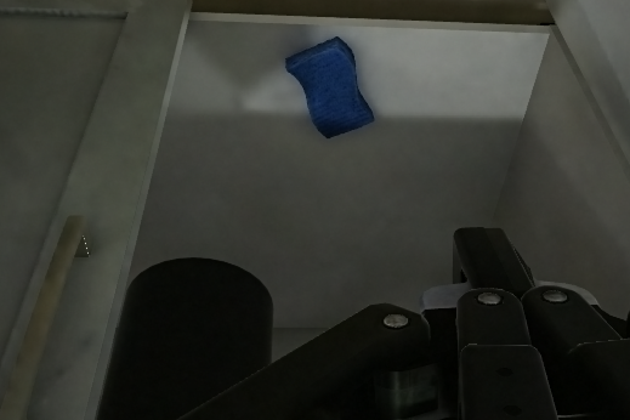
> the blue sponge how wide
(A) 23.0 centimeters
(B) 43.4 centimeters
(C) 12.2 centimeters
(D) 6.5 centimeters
(D)
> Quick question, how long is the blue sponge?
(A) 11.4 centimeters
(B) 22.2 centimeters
(A)
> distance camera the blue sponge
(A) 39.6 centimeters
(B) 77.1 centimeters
(B)
